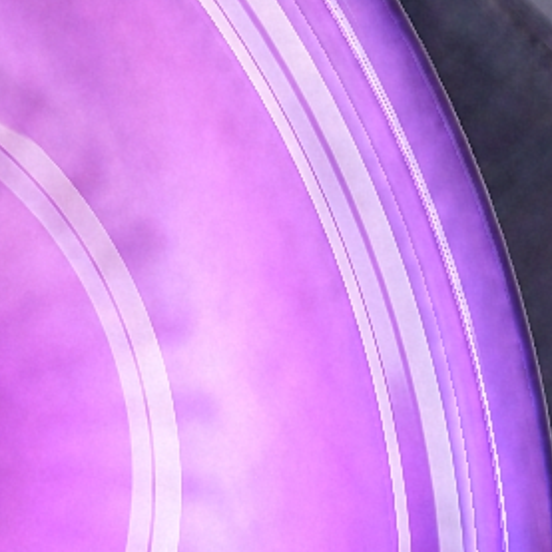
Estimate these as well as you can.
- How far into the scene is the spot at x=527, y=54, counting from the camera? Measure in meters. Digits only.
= 0.270
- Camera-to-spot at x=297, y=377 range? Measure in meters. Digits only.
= 0.204
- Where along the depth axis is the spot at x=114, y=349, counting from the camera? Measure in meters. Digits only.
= 0.284
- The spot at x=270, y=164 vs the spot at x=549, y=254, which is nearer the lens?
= spot at x=270, y=164
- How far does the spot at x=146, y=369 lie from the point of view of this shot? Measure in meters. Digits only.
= 0.282
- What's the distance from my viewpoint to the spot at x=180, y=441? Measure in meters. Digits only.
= 0.279
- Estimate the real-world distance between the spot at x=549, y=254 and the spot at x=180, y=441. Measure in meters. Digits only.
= 0.090
